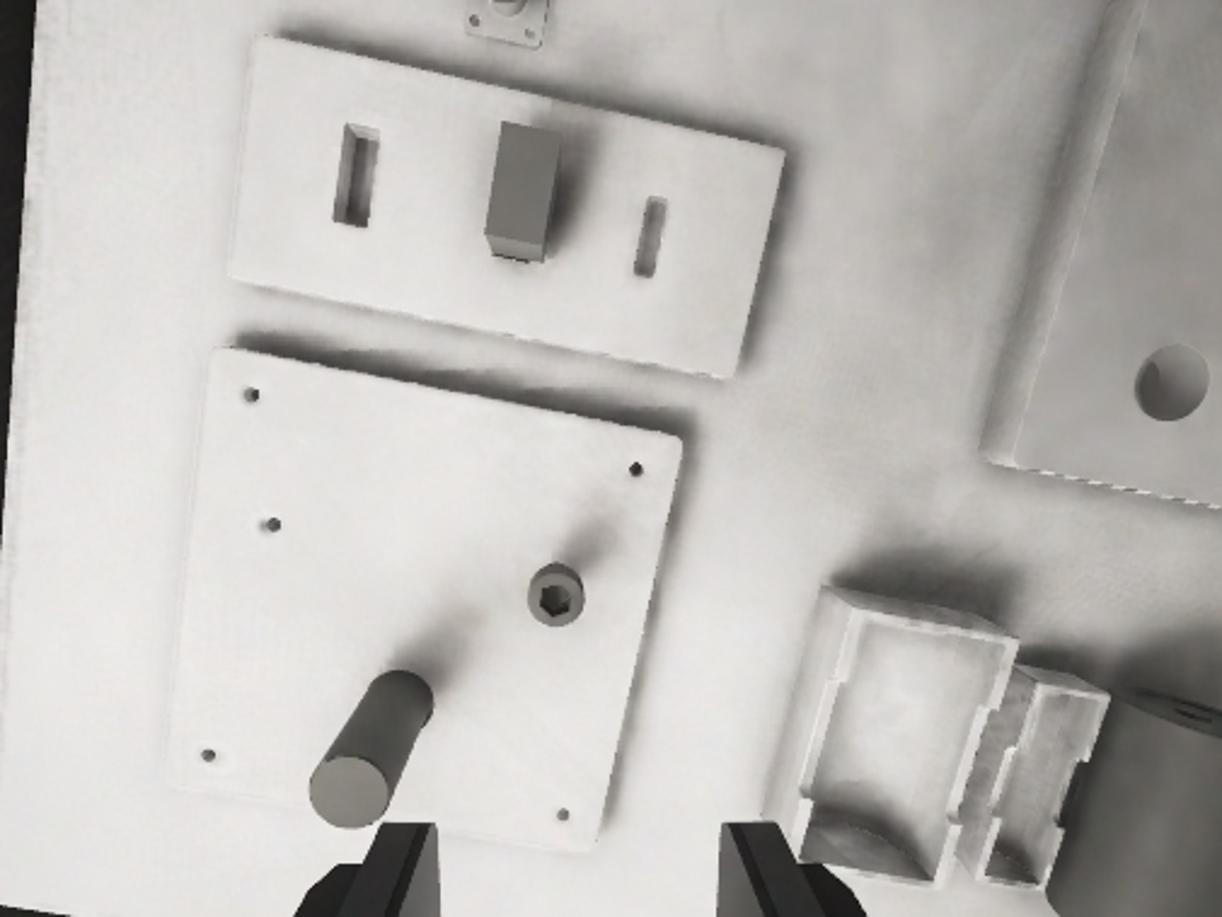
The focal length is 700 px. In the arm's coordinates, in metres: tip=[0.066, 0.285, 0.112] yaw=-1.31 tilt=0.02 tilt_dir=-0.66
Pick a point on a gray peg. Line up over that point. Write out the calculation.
Gray peg: pixel (369, 782)
Where the gripper would land: (569, 672)
Gap right in the picture ≈ -0.039 m
Gap up in the picture ≈ -0.005 m
Picture right, in the arm's axes = (cos(yaw), sin(yaw)) = (cos(-1.31), sin(-1.31)) = (0.258, -0.966)
Picture up, in the arm's axes = (-sin(yaw), cos(yaw)) = (0.966, 0.258)
Move = gap right · picture right + gap up · picture up = -0.039 · (0.258, -0.966) + (-0.005) · (0.966, 0.258) = (-0.015, 0.036) m
Goal = tip + move = (0.066, 0.285) + (-0.015, 0.036) = (0.051, 0.321) m
Length of the move = √((-0.015)² + 0.036²) = 0.039 m
Lined up already (within 0.02 m)? 0.039 ≥ 0.02, so no
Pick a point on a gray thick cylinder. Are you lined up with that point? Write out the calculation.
Gray thick cylinder: pixel (1182, 821)
Where the gripper would land: (569, 672)
Gap right in the picture ≈ 0.138 m
Gap up in the picture ≈ -0.027 m
Picture right, in the arm's axes = (cos(yaw), sin(yaw)) = (cos(-1.31), sin(-1.31)) = (0.258, -0.966)
Picture up, in the arm's axes = (-sin(yaw), cos(yaw)) = (0.966, 0.258)
Move = gap right · picture right + gap up · picture up = 0.138 · (0.258, -0.966) + (-0.027) · (0.966, 0.258) = (0.010, -0.140) m
Goal = tip + move = (0.066, 0.285) + (0.010, -0.140) = (0.076, 0.145) m
Length of the move = √(0.010² + (-0.140)²) = 0.140 m
Lined up (within 0.02 m)? 0.140 ≥ 0.02, so no
